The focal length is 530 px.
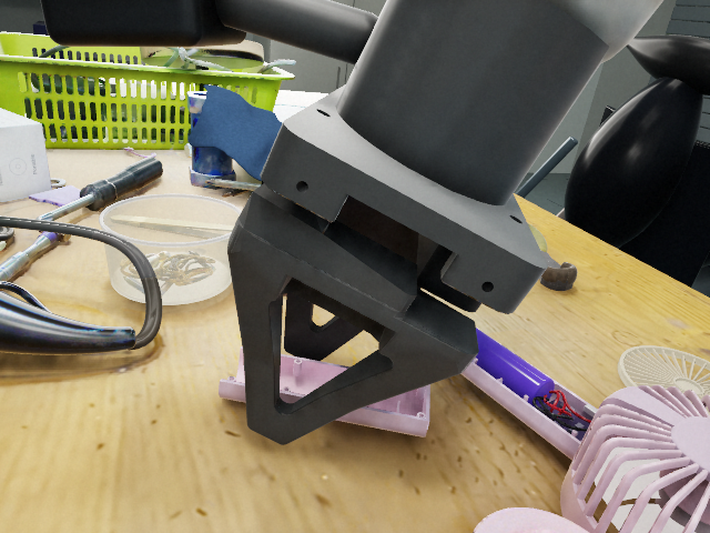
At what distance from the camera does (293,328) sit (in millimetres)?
212

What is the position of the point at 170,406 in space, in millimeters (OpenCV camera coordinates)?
(-67, 51, 193)

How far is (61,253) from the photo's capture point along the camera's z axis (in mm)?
289

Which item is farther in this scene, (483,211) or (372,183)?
(483,211)

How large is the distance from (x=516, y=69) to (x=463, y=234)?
0.132 feet

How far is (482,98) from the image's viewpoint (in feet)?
0.397

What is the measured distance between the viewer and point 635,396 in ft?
0.559

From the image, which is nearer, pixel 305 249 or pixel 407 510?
pixel 305 249

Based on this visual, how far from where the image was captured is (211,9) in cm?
13.9

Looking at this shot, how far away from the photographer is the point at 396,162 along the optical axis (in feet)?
0.422

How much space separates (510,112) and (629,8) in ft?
0.113

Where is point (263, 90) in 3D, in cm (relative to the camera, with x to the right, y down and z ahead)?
(-8.5, -16.4, 49.6)

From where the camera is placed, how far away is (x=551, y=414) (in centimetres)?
18.8

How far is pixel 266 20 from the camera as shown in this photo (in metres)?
0.141

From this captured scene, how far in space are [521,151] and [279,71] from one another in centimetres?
44.1

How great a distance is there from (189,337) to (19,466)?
8.3 cm
